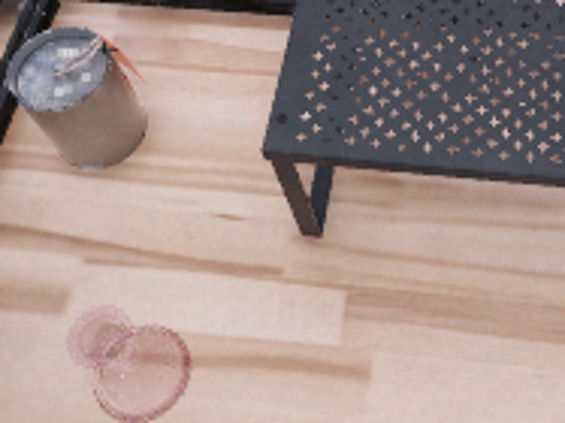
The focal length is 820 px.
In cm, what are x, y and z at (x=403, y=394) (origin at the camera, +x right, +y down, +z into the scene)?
(8.5, 12.7, 58.0)

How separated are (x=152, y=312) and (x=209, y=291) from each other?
4.4 cm

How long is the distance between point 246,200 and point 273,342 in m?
0.12

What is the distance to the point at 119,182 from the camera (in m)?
0.69

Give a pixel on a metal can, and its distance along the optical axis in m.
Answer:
(98, 146), 0.674 m

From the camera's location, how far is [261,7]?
0.74 metres

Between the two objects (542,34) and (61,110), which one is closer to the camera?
(542,34)

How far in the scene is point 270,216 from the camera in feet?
2.16

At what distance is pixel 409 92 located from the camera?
525 mm

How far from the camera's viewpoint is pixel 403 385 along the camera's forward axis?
58.3cm

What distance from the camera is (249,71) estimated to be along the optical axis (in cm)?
72.3

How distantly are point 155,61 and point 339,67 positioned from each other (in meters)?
0.25

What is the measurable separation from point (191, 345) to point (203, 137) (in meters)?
0.18

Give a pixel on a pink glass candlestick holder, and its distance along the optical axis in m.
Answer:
[149, 388], 0.581 m

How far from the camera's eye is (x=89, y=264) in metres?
0.67

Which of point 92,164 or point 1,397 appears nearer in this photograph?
point 1,397

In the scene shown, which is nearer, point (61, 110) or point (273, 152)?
point (273, 152)

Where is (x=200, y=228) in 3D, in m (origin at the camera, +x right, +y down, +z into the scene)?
(-0.061, 0.012, 0.663)

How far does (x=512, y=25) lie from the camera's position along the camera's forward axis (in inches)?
21.07
